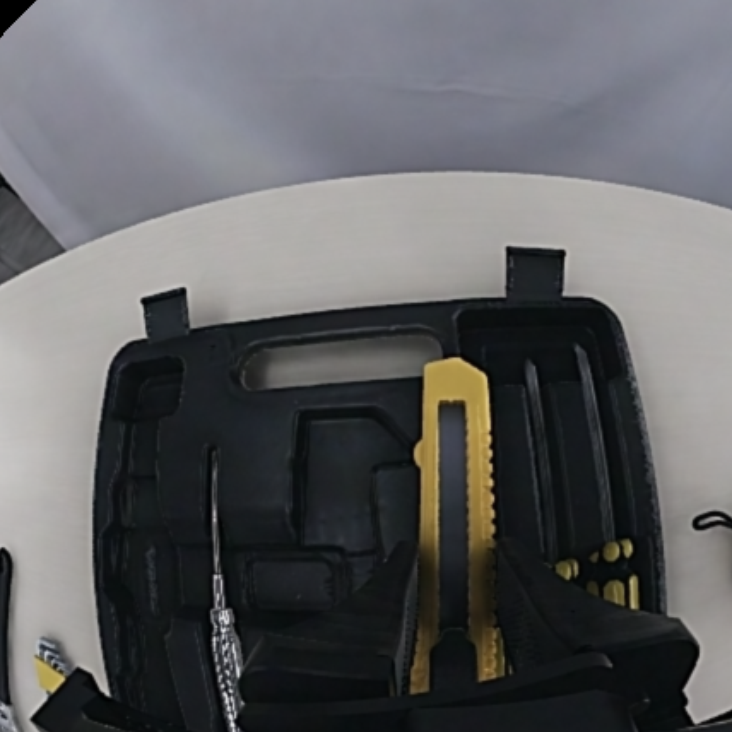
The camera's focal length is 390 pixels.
Between the voltage tester screwdriver at <223, 662> and the adjustable wrench at <9, 566>, the greater distance from the camera belongs to the adjustable wrench.
As the crow flies, the voltage tester screwdriver at <223, 662> to the spot at pixel <139, 602> is 6.5 centimetres.
The scene depth at the spot at pixel <177, 637> is 13.0 centimetres.
The distance from the camera to the yellow utility knife at <467, 483> is 11.7 centimetres.
Looking through the camera, the spot at pixel <469, 101> is about 42.1 centimetres away.
